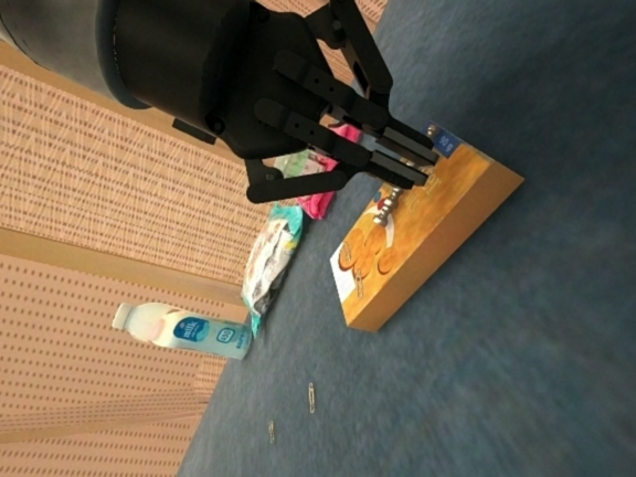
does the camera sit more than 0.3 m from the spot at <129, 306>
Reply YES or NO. YES
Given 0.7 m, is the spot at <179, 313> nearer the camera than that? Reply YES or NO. YES
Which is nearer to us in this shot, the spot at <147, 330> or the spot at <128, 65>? the spot at <128, 65>
